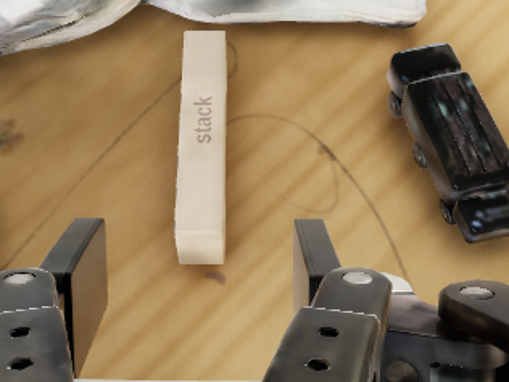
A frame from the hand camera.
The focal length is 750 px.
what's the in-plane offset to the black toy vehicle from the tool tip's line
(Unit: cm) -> 8.6 right and 1.2 up
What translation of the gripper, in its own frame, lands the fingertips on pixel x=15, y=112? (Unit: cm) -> 7.0 left, 1.9 up and 9.7 forward
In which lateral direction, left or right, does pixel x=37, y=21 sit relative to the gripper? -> left
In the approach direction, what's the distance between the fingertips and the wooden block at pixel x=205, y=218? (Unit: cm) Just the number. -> 4.2
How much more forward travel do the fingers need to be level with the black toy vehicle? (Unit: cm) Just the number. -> 6.3
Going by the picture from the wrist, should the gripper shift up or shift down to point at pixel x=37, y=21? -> up
